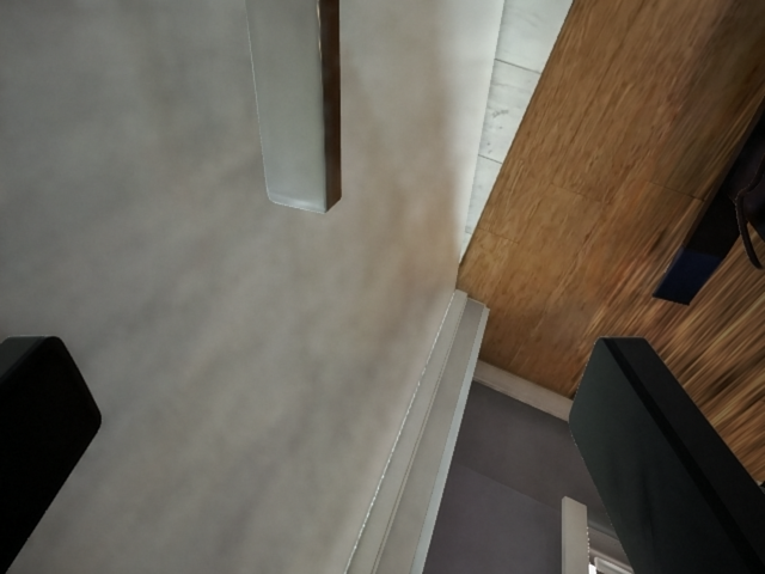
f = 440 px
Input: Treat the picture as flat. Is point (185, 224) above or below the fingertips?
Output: above
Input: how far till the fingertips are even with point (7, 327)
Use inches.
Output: 0.9 inches
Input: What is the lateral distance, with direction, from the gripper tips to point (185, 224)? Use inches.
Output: 2.7 inches left
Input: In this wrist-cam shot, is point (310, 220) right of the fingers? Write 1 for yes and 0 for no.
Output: 0
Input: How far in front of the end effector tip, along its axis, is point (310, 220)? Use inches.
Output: 7.2 inches
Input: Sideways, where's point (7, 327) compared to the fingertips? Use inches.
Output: 3.6 inches left
